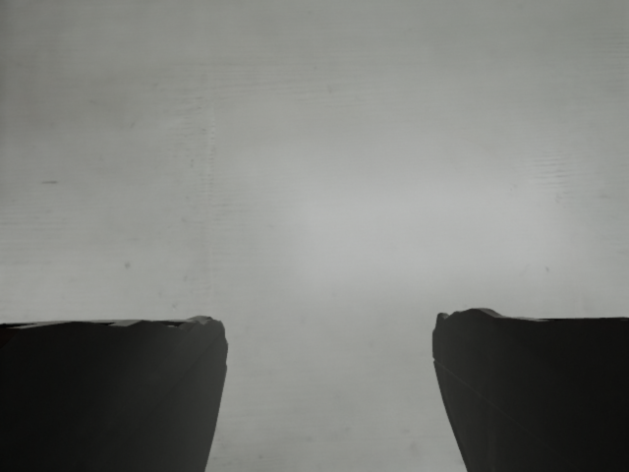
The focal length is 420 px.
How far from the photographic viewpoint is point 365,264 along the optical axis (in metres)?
0.27

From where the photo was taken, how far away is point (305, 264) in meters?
0.27

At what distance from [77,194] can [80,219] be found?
0.061ft

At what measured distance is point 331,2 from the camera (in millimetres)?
319

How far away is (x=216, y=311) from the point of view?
26.5 cm

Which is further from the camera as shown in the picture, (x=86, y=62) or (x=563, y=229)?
(x=86, y=62)

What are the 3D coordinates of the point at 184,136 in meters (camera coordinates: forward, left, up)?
(0.294, 0.091, 0.070)

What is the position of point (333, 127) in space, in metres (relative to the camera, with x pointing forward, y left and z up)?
(0.295, -0.013, 0.076)

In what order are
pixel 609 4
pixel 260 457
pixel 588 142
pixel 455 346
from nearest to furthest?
pixel 455 346
pixel 260 457
pixel 588 142
pixel 609 4

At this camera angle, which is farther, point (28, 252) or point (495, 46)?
point (495, 46)

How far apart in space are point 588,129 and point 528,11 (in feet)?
0.33

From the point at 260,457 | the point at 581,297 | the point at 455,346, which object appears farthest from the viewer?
the point at 581,297

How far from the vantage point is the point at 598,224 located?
27.7 cm

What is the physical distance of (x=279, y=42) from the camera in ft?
1.02

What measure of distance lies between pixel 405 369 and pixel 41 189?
0.876ft

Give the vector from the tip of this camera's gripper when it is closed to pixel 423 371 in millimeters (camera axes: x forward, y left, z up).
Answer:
(178, -62, -71)

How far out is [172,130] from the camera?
295mm

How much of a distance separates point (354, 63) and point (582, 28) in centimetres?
17.2

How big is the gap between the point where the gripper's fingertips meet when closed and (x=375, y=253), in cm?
19.8

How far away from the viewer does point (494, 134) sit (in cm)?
29.3

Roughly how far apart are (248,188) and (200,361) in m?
0.23

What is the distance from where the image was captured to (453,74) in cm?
30.4

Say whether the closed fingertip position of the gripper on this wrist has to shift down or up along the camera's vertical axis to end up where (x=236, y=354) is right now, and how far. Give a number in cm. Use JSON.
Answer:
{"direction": "down", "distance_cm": 6.1}

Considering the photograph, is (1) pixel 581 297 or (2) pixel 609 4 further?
(2) pixel 609 4

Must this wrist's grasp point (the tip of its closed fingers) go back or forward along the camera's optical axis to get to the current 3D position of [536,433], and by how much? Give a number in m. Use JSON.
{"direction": "back", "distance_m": 0.031}

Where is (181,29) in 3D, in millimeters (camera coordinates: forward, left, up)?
(315, 100, 155)

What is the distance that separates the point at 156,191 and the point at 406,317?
18.4 cm
